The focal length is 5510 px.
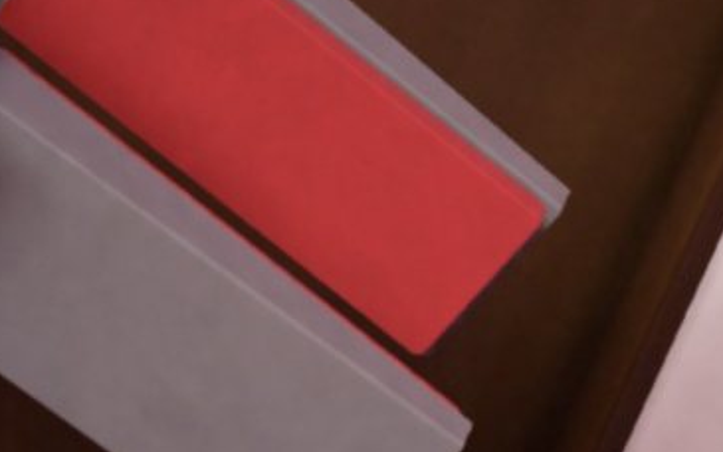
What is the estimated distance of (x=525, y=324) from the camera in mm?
1196

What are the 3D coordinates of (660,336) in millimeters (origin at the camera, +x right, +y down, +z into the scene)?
(62, 23, 1146)

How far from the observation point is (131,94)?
0.560m

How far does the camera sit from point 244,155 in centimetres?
56.0

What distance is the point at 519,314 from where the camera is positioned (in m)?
1.194

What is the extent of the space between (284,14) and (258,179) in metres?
0.019

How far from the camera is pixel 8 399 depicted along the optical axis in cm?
120.9

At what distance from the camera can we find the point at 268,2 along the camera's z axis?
0.552 meters

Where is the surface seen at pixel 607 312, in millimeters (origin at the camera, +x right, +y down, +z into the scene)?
(53, 19, 1194)

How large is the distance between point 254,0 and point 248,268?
50 mm

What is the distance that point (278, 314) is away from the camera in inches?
20.02

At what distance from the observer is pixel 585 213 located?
3.875ft

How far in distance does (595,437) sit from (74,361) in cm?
65.8

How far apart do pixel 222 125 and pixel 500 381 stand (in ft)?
2.123

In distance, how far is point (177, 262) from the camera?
50.8 cm

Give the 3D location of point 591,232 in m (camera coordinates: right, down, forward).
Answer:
(0.049, 0.001, 1.184)
